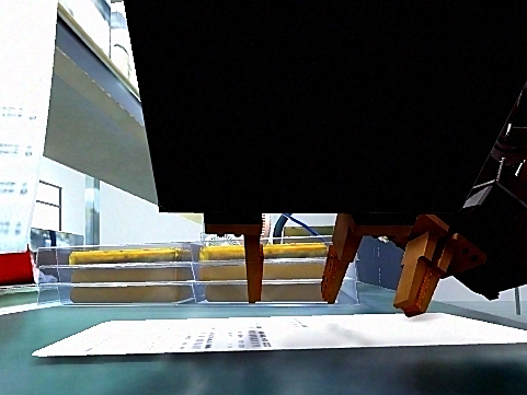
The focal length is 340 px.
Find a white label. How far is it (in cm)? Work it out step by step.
Pixel: (275, 324)
Edges: (266, 323), (304, 322)
Size in pixels = √((304 - 266)² + (323 - 322)²) = 38 px
True size ≈ 2.4 cm
Distance from the camera = focal length × true size / size in pixels = 340 × 2.4 / 38 = 21.5 cm
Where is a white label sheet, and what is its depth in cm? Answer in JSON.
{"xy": [331, 337], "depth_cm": 16.9}
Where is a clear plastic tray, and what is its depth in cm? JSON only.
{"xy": [122, 258], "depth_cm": 37.0}
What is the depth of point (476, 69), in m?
0.115
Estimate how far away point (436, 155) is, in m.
0.134
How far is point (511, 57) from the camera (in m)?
0.113
